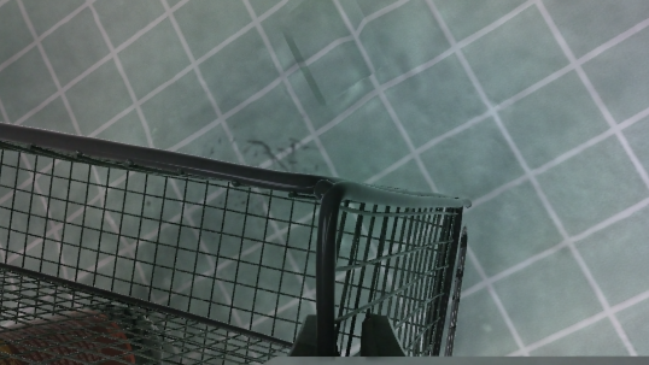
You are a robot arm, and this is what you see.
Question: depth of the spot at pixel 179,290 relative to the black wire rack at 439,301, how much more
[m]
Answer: Close to 0.100 m.

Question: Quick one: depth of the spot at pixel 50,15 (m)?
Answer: 0.449 m.

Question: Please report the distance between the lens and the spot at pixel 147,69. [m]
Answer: It's about 0.421 m away.

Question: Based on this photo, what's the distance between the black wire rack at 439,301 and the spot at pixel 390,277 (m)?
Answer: Close to 0.059 m.

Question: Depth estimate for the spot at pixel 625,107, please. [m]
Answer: The camera is 0.326 m from the spot at pixel 625,107.

